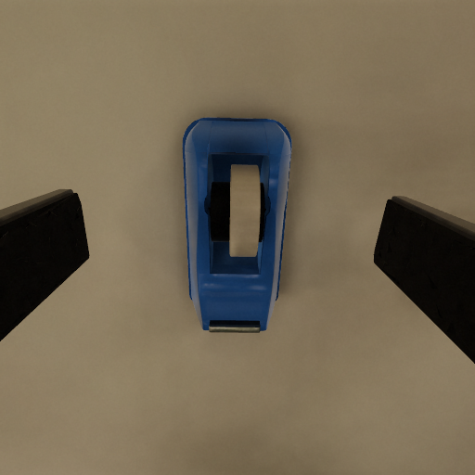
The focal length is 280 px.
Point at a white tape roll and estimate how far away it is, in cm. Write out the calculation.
Location: (247, 239)
Edge pixels: (245, 165), (245, 256)
Apparent size = 256 - 165 = 91 px
Actual size: about 3.9 cm
Depth = focal length * actual size / apparent size = 280 * 3.9 / 91 = 12.0 cm
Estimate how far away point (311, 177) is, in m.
0.156
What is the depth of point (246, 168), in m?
0.117
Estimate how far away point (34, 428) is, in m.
0.228
